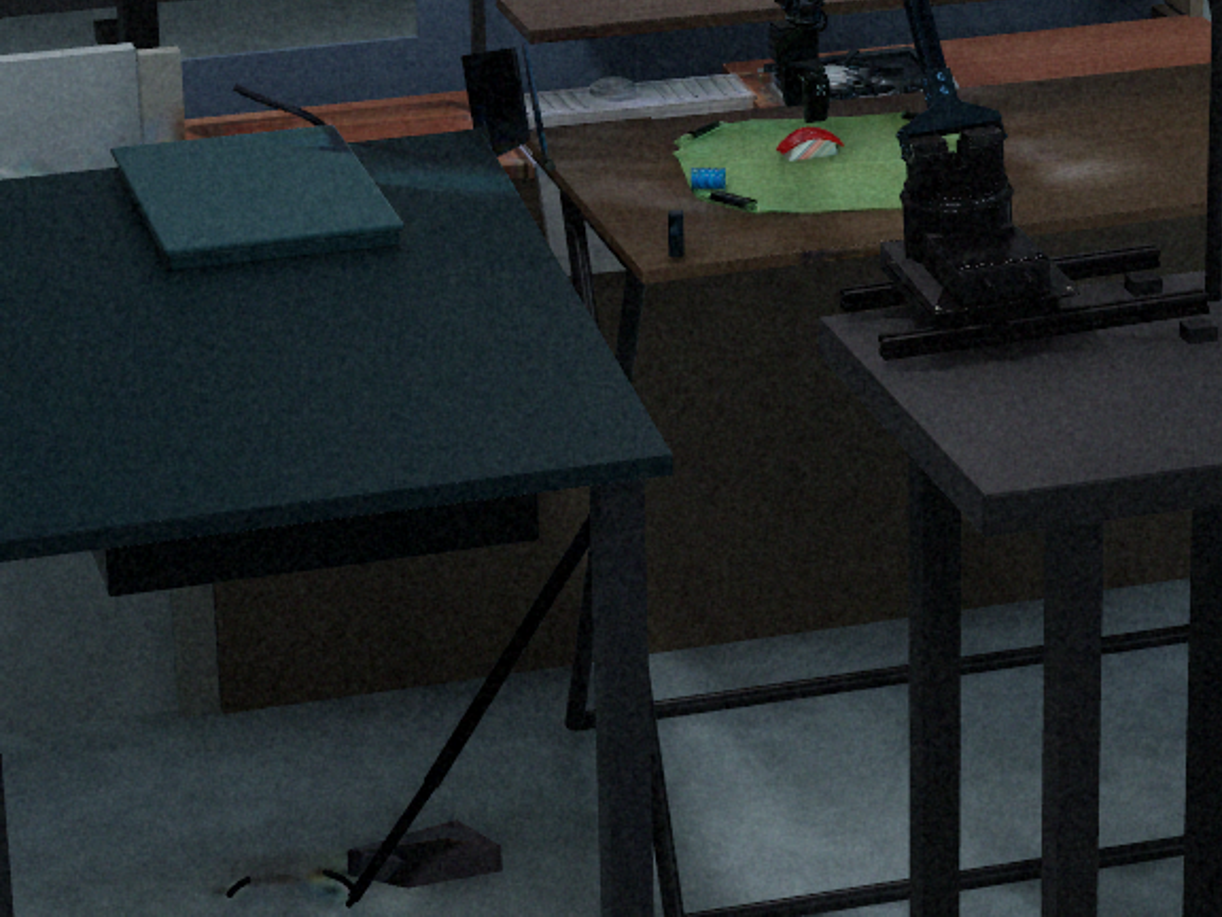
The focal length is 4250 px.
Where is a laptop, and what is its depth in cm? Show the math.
Pixel: (295, 192)
Edges: (139, 210), (375, 183)
Span in pixels = √((375 − 139)² + (210 − 183)²) = 238 px
True span ≈ 24.3 cm
Distance from the camera = focal length × true span / span in pixels = 4250 × 24.3 / 238 = 433.9 cm
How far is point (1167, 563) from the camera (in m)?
5.255
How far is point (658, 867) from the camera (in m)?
4.435
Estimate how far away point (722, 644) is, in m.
5.113
